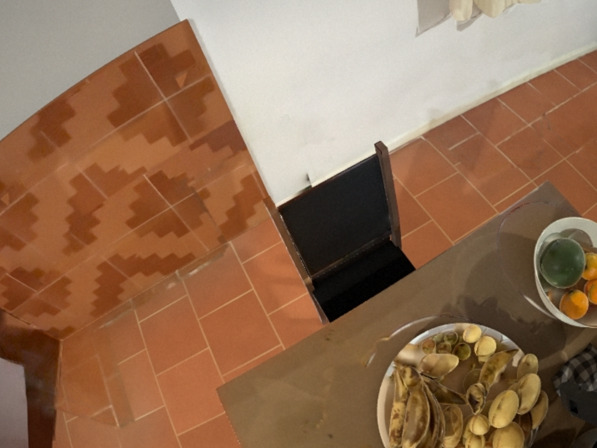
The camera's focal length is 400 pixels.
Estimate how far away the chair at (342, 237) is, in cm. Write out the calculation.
Actual span ~ 31.8 cm
Endpoints: (292, 262), (398, 211)
Apparent span = sqrt((398 - 292)**2 + (262 - 211)**2) = 118 px
Depth = focal length * actual span / apparent span = 400 * 31.8 / 118 = 107.8 cm
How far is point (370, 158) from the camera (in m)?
0.900
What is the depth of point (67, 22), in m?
0.844
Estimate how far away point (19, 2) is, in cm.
72.8
